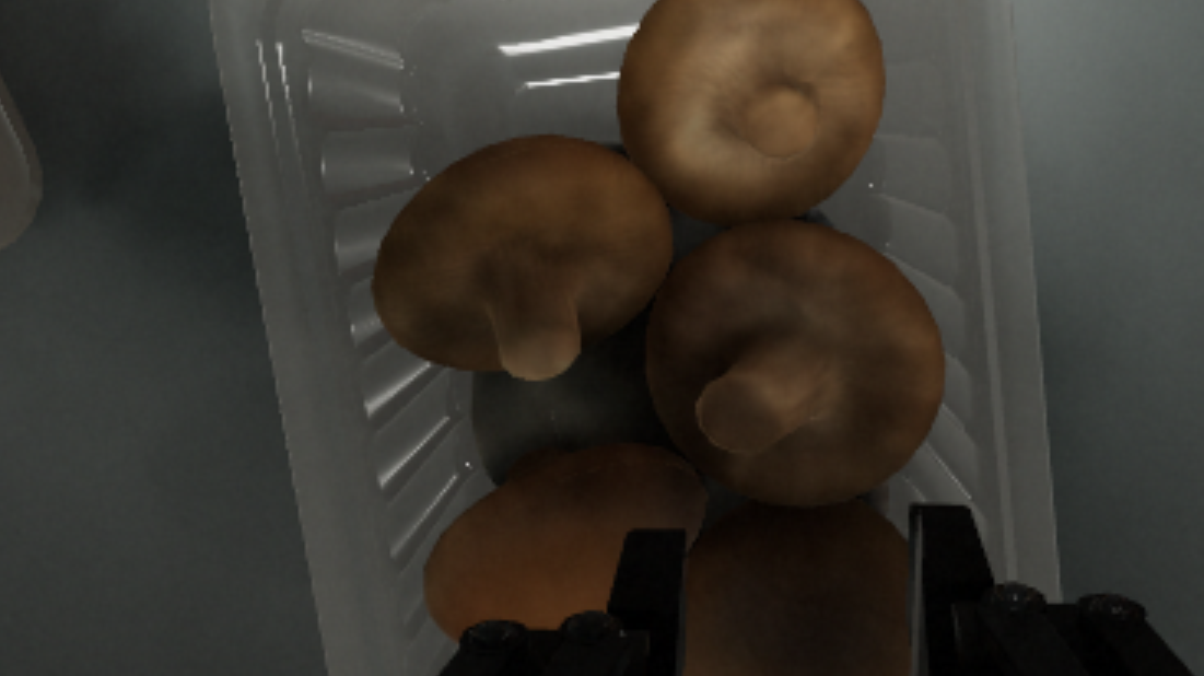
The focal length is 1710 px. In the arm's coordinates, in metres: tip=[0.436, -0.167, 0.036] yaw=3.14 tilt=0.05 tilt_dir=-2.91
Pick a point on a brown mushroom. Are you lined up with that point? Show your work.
Brown mushroom: at (834, 339)
Going straight down, the gripper lands at: (775, 400)
Error right in the picture ≈ 0.011 m
Error up in the picture ≈ 0.004 m
Picture right, in the arm's axes = (cos(yaw), sin(yaw)) = (cos(3.14), sin(3.14)) = (-1.000, 0.002)
Picture up, in the arm's axes = (-sin(yaw), cos(yaw)) = (-0.002, -1.000)
Move = error right × picture right + error up × picture up = 0.011 × (-1.000, 0.002) + 0.004 × (-0.002, -1.000) = (-0.011, -0.004) m
Target = tip + move = (0.436, -0.167) + (-0.011, -0.004) = (0.425, -0.171) m
Distance to move = √((-0.011)² + (-0.004)²) = 0.012 m
Lined up (within 0.02 m)? 0.012 < 0.02, so yes
